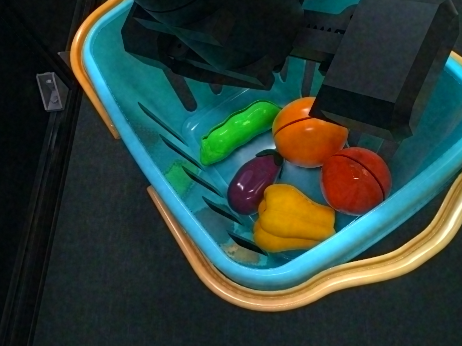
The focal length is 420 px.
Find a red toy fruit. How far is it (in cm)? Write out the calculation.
Position in the image: (380, 177)
Edges: (345, 148), (391, 187)
Span in pixels = sqrt((391 - 345)**2 + (187 - 148)**2) = 60 px
True span ~ 4.3 cm
Distance from the camera = focal length * true span / span in pixels = 420 * 4.3 / 60 = 30.1 cm
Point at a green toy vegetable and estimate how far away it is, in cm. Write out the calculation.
Position in the image: (245, 122)
Edges: (200, 155), (276, 106)
Span in pixels = sqrt((276 - 200)**2 + (155 - 106)**2) = 90 px
True span ~ 7.9 cm
Distance from the camera = focal length * true span / span in pixels = 420 * 7.9 / 90 = 36.9 cm
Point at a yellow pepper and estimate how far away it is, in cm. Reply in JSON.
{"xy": [298, 225], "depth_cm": 28.9}
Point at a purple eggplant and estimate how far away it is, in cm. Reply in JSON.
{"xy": [241, 191], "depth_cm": 32.5}
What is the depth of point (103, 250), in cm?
36.5
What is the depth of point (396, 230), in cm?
32.5
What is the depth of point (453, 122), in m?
0.239
